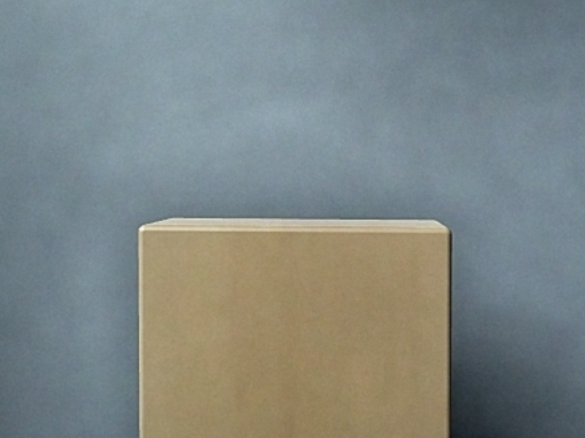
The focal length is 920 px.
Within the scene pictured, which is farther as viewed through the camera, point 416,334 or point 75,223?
point 75,223

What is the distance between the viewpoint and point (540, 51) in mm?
114

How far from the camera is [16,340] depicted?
0.392 ft

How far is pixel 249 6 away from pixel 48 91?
0.027 meters

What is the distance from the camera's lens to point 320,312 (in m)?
0.086

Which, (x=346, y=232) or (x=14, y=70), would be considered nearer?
(x=346, y=232)

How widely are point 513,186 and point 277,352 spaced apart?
0.143ft

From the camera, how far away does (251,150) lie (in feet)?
0.384

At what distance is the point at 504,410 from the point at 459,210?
0.026m

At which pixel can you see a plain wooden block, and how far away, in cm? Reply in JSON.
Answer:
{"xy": [260, 433], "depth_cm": 8.7}

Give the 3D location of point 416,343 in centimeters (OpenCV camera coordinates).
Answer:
(1.2, 1.2, 8.5)

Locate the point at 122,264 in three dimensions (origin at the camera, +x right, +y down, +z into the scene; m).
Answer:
(-0.021, 0.006, 0.118)

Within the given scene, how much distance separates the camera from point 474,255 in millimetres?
115

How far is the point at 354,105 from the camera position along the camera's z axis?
116 mm

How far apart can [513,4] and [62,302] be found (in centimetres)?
6.8

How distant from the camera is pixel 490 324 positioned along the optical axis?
0.115 metres

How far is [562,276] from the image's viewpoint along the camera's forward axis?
0.374 feet

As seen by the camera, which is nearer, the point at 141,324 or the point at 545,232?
the point at 141,324
